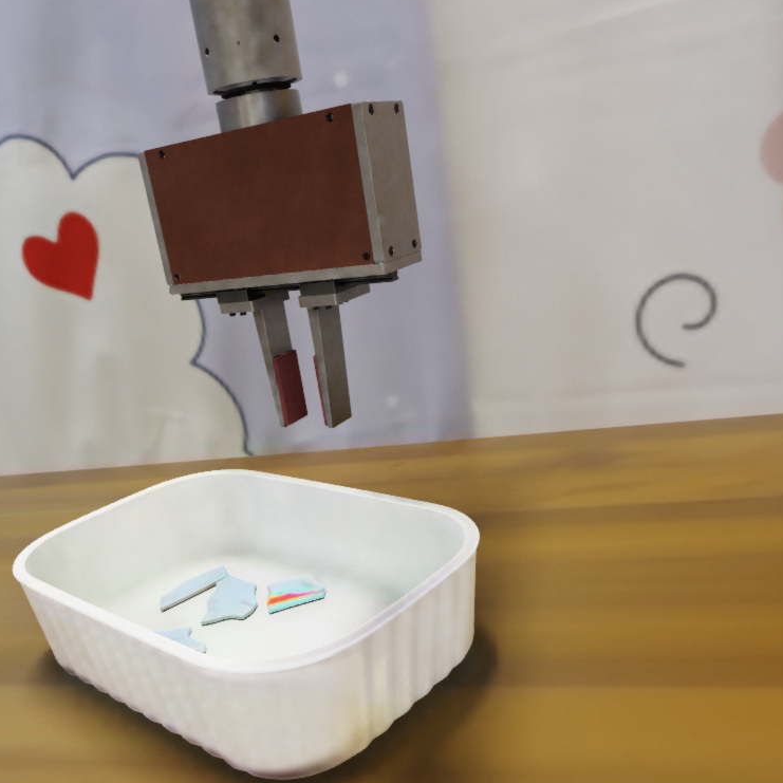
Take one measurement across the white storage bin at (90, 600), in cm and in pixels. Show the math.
Physical span ~ 22.8 cm
Opposite edges: (18, 580), (461, 660)
Span in the image = sqrt((461 - 18)**2 + (660 - 580)**2) = 450 px
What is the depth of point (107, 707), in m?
0.420
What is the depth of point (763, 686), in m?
0.354
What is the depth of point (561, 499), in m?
0.575
